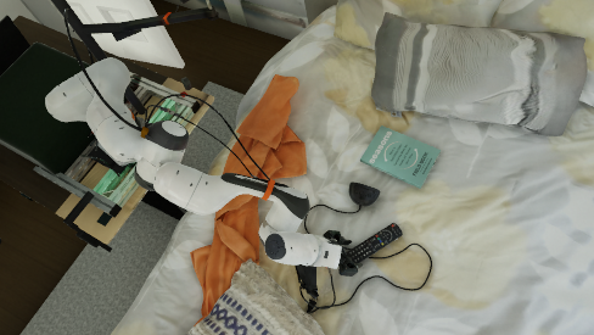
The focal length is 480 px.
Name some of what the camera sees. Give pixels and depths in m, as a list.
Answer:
- black remote control (386, 234): 1.525 m
- gray striped pillow (515, 71): 1.493 m
- teal book (408, 167): 1.615 m
- black corded electronic gadget (365, 200): 1.573 m

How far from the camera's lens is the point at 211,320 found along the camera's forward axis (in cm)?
138.5

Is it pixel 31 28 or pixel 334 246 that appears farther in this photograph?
pixel 31 28

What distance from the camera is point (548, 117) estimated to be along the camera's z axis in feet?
5.06

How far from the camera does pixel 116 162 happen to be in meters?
1.72

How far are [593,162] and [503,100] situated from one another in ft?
1.18

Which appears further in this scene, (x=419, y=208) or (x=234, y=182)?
(x=419, y=208)

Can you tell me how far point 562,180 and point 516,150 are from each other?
17.1 cm

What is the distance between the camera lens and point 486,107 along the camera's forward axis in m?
1.54

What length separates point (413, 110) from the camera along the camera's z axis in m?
1.71

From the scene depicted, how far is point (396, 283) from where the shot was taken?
1475 mm

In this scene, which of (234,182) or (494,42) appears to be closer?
(234,182)

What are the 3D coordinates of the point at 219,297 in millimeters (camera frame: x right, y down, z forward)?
(-228, 386, 1443)

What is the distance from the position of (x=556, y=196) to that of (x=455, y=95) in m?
0.45

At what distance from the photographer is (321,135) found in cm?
174.8

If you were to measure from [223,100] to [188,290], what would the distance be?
4.688ft

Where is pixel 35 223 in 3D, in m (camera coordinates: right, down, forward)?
(-1.353, 0.289, 2.540)

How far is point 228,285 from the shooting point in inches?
59.23
